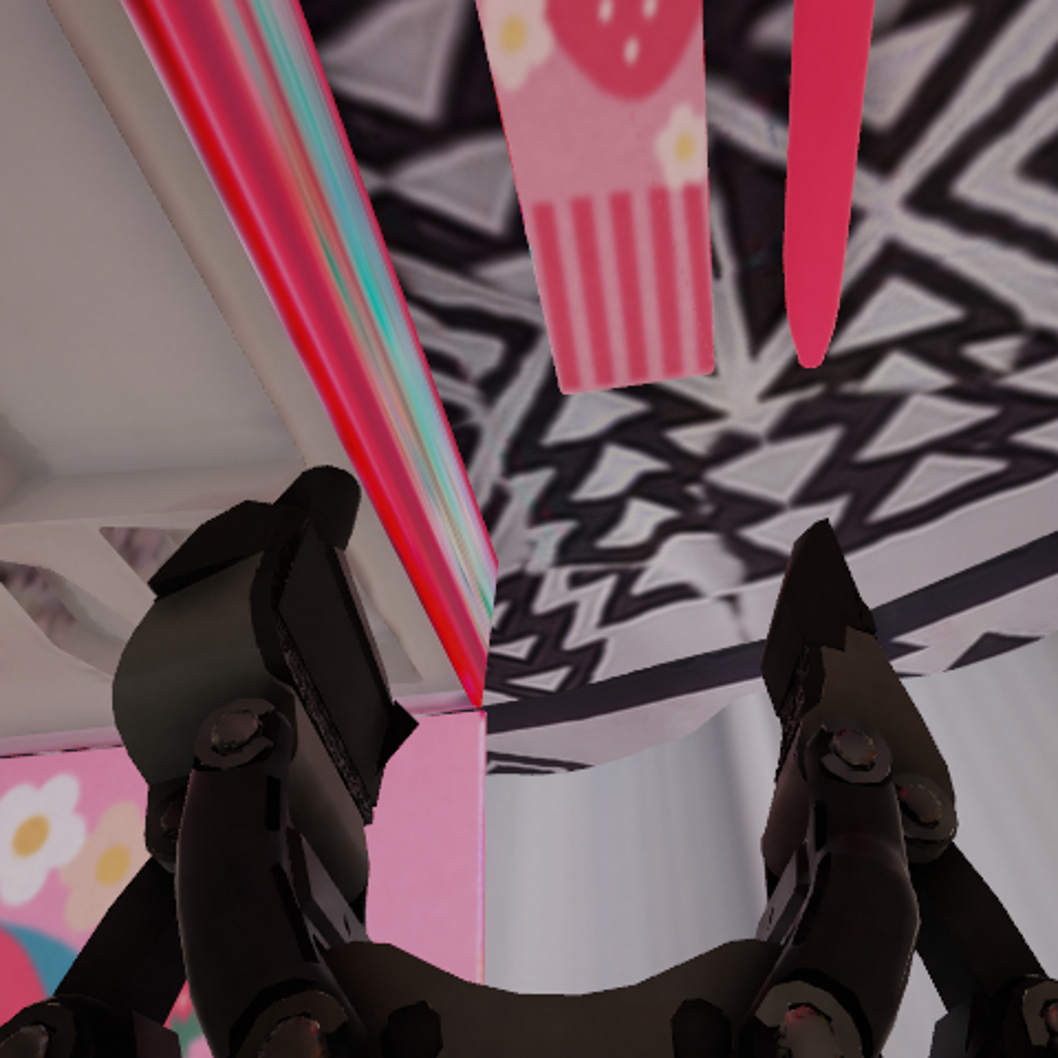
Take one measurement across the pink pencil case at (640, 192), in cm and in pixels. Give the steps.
Real size: about 4.2 cm
Edge pixels: (518, 197), (709, 190)
Size in pixels = sqrt((709 - 518)^2 + (197 - 190)^2) = 191 px
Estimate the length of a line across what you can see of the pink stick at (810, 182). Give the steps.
Real size: about 1.4 cm
Edge pixels: (787, 181), (852, 184)
Size in pixels = sqrt((852 - 787)^2 + (184 - 181)^2) = 65 px
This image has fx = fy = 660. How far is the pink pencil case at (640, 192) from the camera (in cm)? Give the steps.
Depth = focal length * real size / size in pixels = 660 * 4.2 / 191 = 14.5 cm
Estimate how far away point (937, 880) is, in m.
0.081
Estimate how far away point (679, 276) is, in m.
0.158
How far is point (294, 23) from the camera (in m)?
0.132
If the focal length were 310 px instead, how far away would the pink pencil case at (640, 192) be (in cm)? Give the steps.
Depth = focal length * real size / size in pixels = 310 * 4.2 / 191 = 6.8 cm
